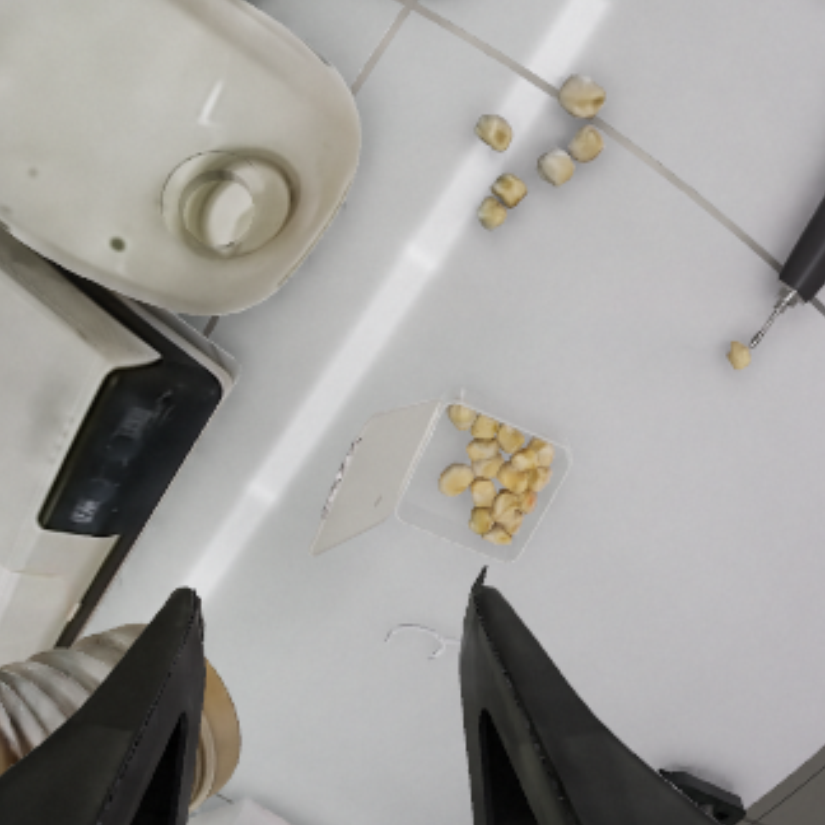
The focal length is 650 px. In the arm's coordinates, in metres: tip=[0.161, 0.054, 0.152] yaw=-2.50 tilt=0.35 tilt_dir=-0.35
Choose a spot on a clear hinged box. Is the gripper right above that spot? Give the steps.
Clear hinged box: at (395, 482)
Where the gripper would land: (405, 412)
Error right in the picture ≈ -0.003 m
Error up in the picture ≈ -0.032 m
Picture right, in the arm's axes = (cos(yaw), sin(yaw)) = (cos(-2.50), sin(-2.50)) = (-0.801, -0.598)
Picture up, in the arm's axes = (-sin(yaw), cos(yaw)) = (0.598, -0.801)
Move = error right * picture right + error up * picture up = -0.003 * (-0.801, -0.598) + (-0.032) * (0.598, -0.801) = (-0.017, 0.027) m
Goal = tip + move = (0.161, 0.054) + (-0.017, 0.027) = (0.144, 0.081) m
Length of the move = sqrt((-0.017)^2 + 0.027^2) = 0.032 m
Lined up (within 0.02 m)? 0.032 >= 0.02, so no
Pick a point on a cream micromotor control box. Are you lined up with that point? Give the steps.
Cream micromotor control box: at (98, 29)
Where the gripper would land: (405, 412)
Error right in the picture ≈ -0.086 m
Error up in the picture ≈ 0.113 m
Picture right, in the arm's axes = (cos(yaw), sin(yaw)) = (cos(-2.50), sin(-2.50)) = (-0.801, -0.598)
Picture up, in the arm's axes = (-sin(yaw), cos(yaw)) = (0.598, -0.801)
Move = error right * picture right + error up * picture up = -0.086 * (-0.801, -0.598) + 0.113 * (0.598, -0.801) = (0.136, -0.039) m
Goal = tip + move = (0.161, 0.054) + (0.136, -0.039) = (0.297, 0.015) m
Length of the move = sqrt(0.136^2 + (-0.039)^2) = 0.141 m
Lined up (within 0.02 m)? 0.141 >= 0.02, so no
